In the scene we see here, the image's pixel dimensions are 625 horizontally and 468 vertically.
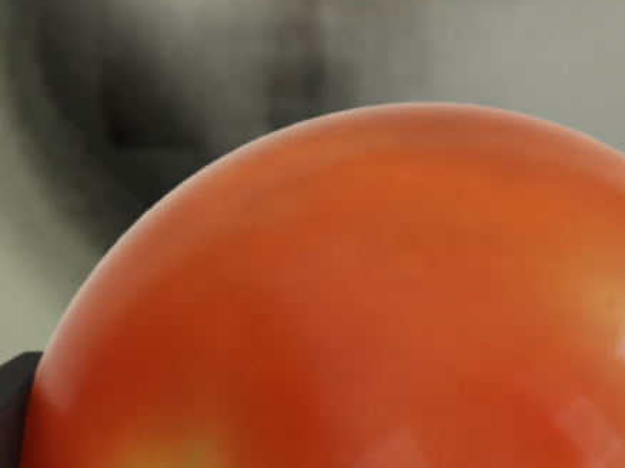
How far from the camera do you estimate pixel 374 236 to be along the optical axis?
0.088 m

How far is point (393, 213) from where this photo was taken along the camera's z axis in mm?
89

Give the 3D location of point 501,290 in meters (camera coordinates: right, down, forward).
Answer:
(0.011, 0.003, 0.085)

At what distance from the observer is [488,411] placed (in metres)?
0.082

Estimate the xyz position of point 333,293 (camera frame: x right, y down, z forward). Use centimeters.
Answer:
(0.1, 0.4, 8.6)

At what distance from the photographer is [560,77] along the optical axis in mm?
333

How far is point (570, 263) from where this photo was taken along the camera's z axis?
0.087m

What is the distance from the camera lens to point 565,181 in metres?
0.092

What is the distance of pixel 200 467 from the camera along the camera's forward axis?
0.087 m

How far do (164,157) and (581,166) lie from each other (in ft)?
0.831

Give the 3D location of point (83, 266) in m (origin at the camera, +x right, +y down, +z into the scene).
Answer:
(-0.057, 0.008, 0.351)

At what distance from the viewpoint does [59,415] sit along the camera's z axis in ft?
0.315

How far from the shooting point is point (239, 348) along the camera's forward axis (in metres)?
0.087
